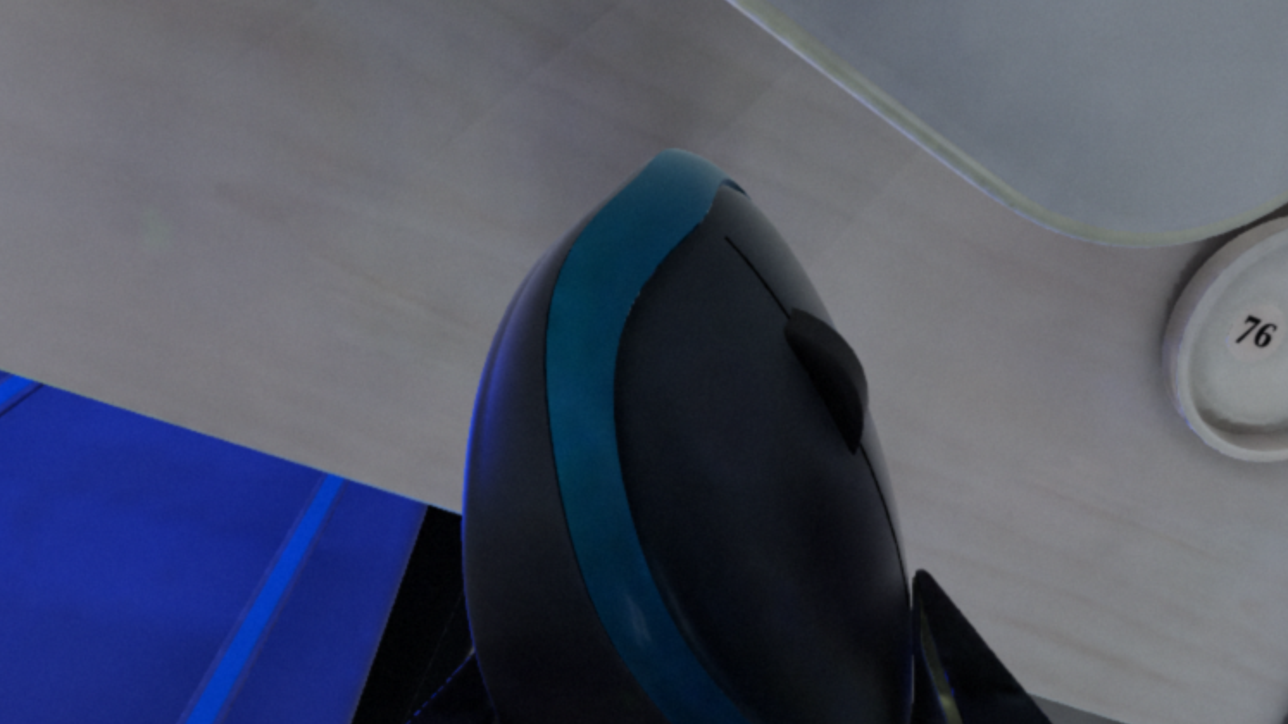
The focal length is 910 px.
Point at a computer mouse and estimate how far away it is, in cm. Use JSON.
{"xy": [612, 388], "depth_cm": 6.6}
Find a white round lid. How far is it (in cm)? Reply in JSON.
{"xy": [1254, 371], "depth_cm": 24.3}
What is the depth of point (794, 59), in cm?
19.7
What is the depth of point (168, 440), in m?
0.659
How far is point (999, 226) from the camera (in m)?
0.219
